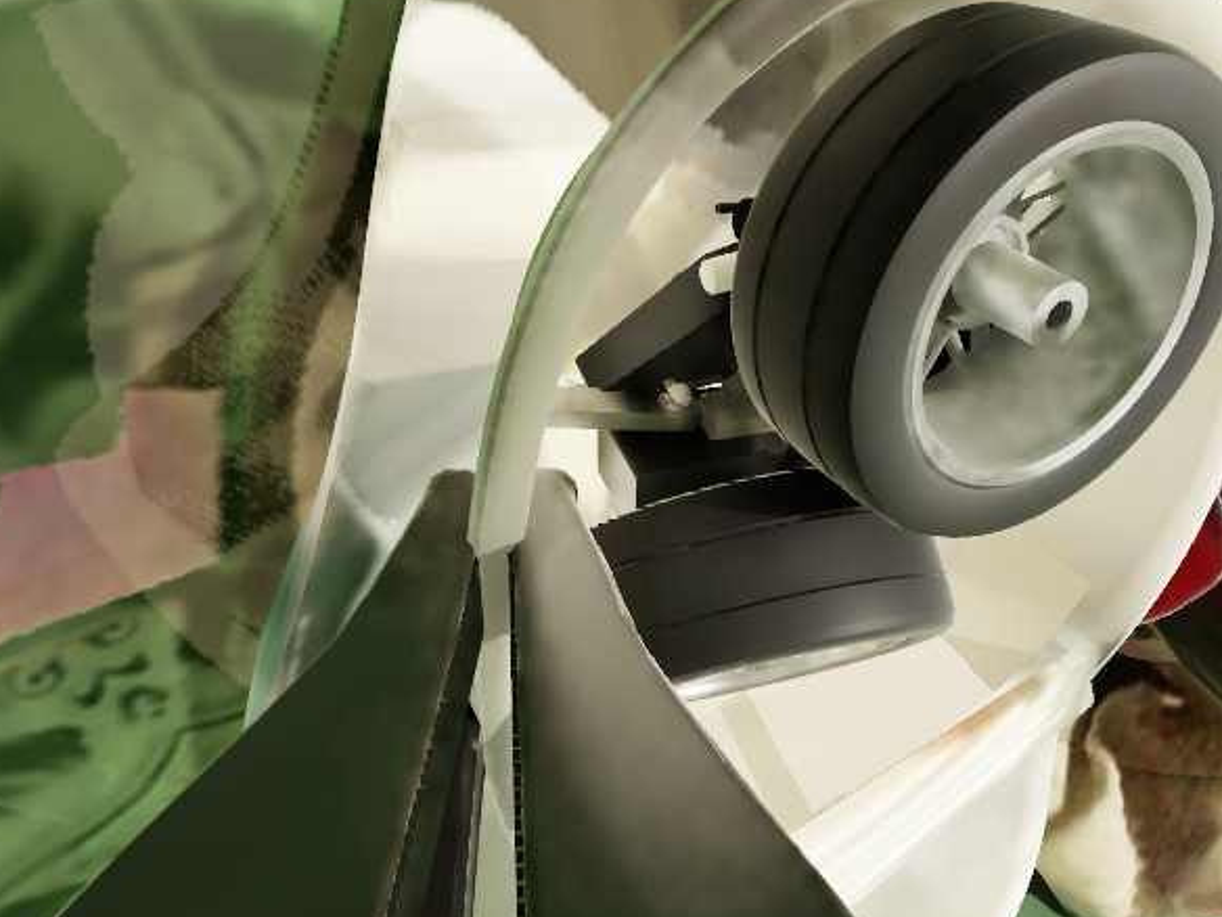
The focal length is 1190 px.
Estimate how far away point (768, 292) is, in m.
0.107
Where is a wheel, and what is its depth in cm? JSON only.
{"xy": [873, 174], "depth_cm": 9.8}
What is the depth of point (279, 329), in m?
0.198
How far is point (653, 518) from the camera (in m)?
0.130
